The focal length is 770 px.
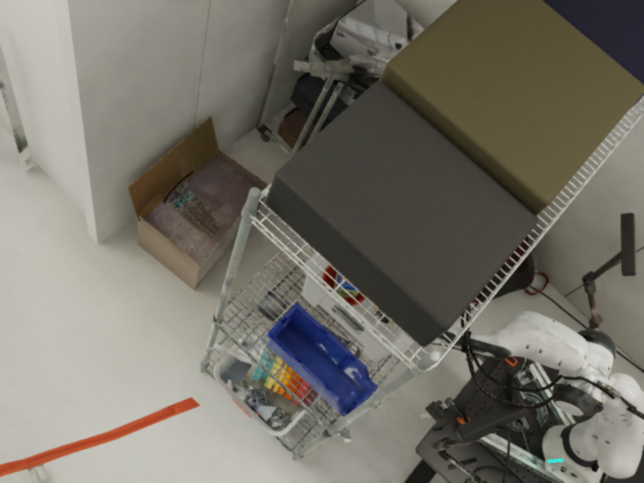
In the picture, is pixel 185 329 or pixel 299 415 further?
pixel 185 329

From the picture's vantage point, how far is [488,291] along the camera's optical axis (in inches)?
133.39

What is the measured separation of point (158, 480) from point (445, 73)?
76.20 inches

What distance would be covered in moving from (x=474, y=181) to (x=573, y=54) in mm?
427

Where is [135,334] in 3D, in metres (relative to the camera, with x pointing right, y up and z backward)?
(-0.740, -0.367, -3.067)

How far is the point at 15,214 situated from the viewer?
314.7cm

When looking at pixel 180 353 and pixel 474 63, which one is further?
pixel 180 353

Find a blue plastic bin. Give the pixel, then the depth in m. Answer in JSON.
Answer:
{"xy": [304, 334], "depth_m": 2.455}

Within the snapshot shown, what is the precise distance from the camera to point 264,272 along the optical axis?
10.778ft

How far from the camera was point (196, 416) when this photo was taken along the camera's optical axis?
2998 millimetres

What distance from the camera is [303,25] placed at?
300.3 cm

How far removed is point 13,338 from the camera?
9.715 ft

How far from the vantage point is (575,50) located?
5.939 feet

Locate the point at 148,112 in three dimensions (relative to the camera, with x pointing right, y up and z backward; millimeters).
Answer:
(-579, 430, -2585)

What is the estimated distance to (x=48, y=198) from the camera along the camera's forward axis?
320.3cm

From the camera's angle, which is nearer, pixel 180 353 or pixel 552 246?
pixel 180 353

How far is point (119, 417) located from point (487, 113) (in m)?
1.932

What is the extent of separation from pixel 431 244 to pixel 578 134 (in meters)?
0.445
